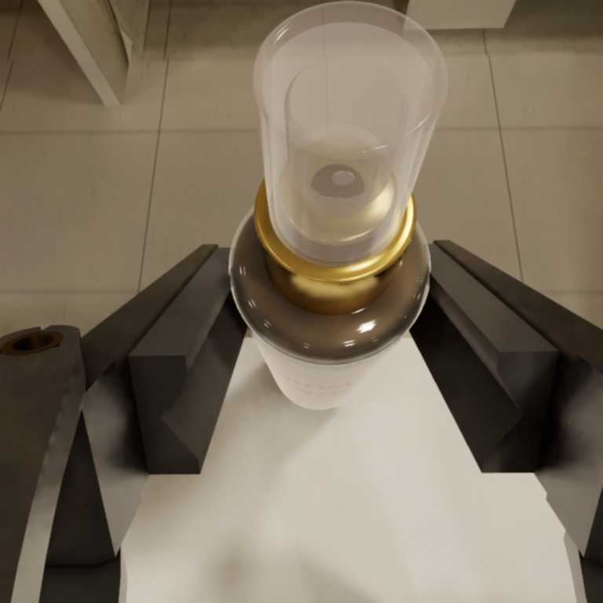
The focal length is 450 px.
camera to point column 385, row 250 distance pls
2.7 inches

Measured from the camera, is point column 104, row 596 farther than the pink spray bottle near column 359, row 308?
no

Tell me the distance from the viewpoint to point column 282, row 266.
2.7 inches

Of point column 70, row 372 and point column 342, row 298, which lies nearer to the camera?
point column 70, row 372

How far into the scene is point column 211, row 396, counting from the camera?
3.0 inches

How far is point column 495, row 440 from me, looking through this camera?
2.5 inches

